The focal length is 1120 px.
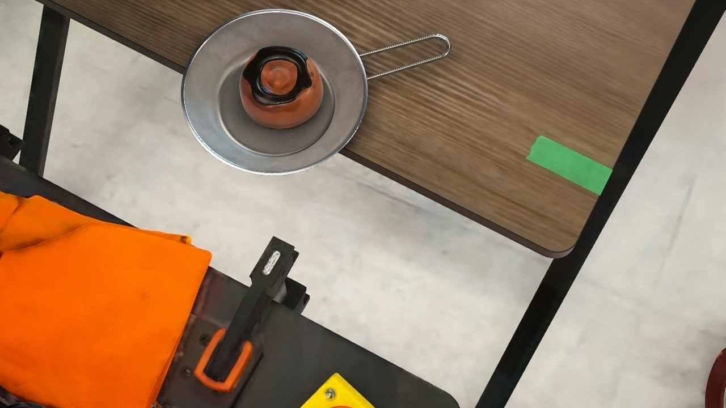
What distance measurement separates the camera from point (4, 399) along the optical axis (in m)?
0.717

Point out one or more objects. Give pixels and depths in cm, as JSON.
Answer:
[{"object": "brown toy doughnut", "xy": [276, 91], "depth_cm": 81.8}, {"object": "silver pan", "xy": [223, 104], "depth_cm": 84.0}, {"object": "clamp", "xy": [228, 356], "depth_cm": 73.2}]

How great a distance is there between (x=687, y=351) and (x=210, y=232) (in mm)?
669

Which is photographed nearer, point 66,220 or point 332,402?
point 332,402

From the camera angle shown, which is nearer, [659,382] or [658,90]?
[658,90]

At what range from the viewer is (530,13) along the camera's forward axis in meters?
0.880

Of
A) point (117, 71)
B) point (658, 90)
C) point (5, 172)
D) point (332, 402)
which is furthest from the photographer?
point (117, 71)

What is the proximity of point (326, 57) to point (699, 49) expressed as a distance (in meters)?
0.397

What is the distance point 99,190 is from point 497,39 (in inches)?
32.90

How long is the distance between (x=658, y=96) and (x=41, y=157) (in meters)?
0.778

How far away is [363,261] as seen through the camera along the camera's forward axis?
1.539 meters

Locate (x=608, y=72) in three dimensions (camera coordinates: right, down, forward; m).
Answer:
(0.190, -0.101, 0.862)

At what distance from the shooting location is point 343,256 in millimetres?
1540

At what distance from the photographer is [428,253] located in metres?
1.549

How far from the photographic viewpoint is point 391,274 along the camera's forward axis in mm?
1535

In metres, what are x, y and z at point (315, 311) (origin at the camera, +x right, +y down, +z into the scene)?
(-0.065, 0.146, 1.508)

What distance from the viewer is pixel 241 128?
0.833m

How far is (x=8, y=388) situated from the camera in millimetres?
724
